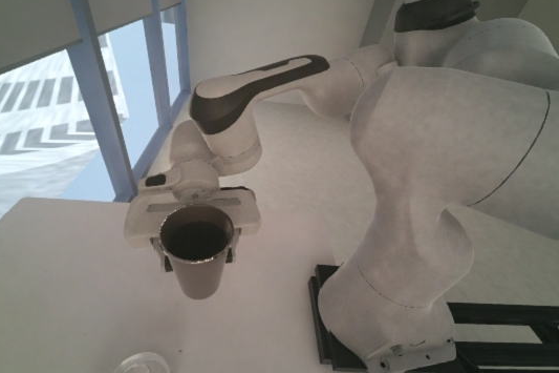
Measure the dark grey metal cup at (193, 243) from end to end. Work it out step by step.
Actual size ≈ 12.2 cm
Opposite edges: (180, 288), (205, 203)
Size in the image = √((205 − 180)² + (288 − 203)²) = 89 px
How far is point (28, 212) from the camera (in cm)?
56.8
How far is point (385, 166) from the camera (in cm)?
23.5
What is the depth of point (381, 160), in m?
0.234
